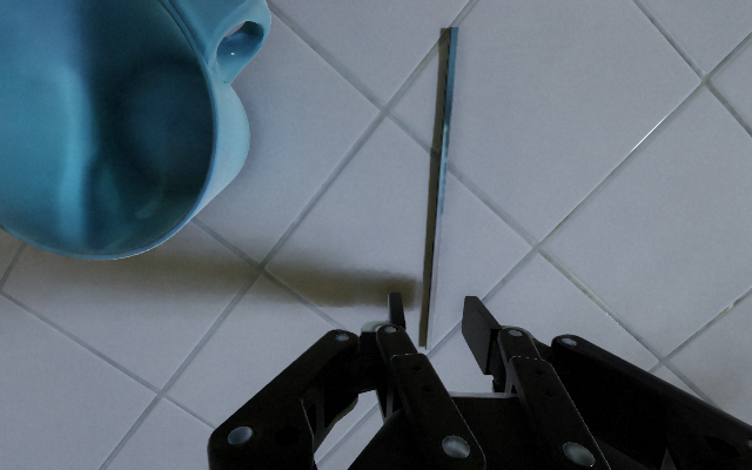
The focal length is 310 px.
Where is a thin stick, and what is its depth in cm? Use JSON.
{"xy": [451, 45], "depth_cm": 14.9}
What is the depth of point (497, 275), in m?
0.180
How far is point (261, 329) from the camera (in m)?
0.191
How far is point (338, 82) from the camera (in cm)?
15.6
